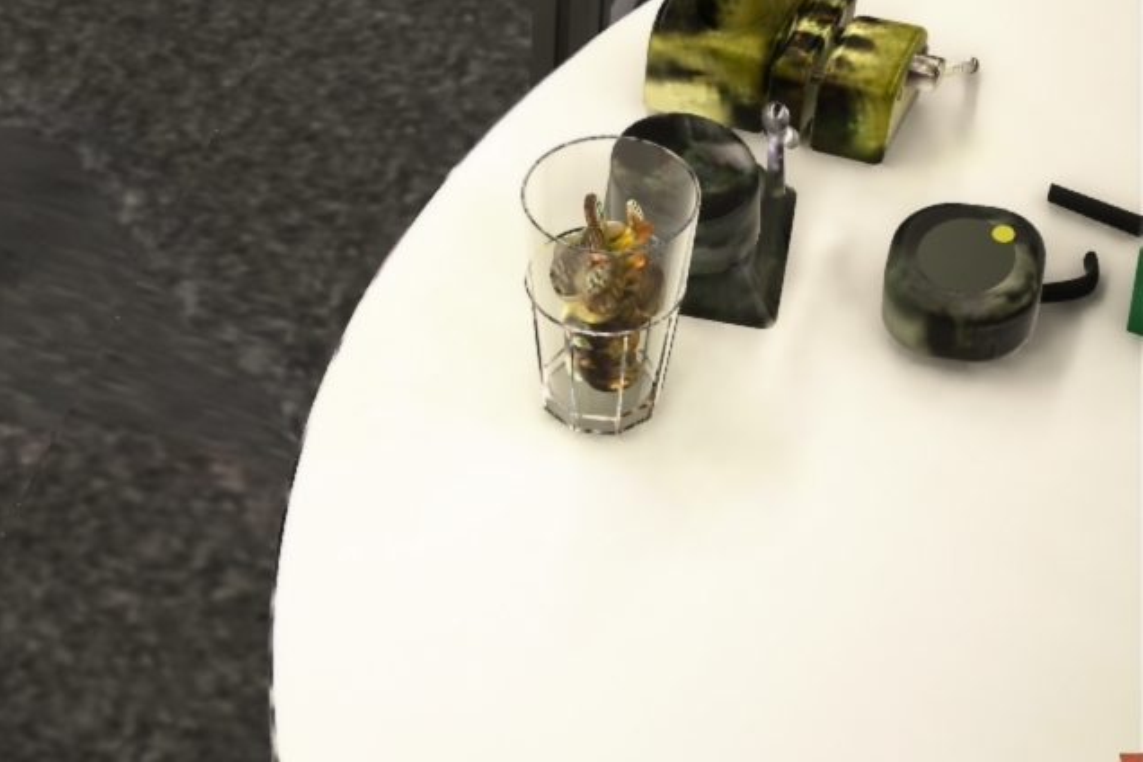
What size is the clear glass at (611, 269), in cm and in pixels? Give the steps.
Physical size ≈ 13.3 cm
Endpoints: (611, 135), (611, 434)
Size in the image = 434 − 135 = 299 px
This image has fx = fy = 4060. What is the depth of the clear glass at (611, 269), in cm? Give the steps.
Distance = focal length × physical size ÷ size in the image = 4060 × 13.3 ÷ 299 = 180.6 cm
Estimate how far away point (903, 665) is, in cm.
168.9
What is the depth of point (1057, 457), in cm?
178.2
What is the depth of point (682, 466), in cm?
177.5
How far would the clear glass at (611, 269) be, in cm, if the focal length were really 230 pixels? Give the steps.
Distance = focal length × physical size ÷ size in the image = 230 × 13.3 ÷ 299 = 10.2 cm
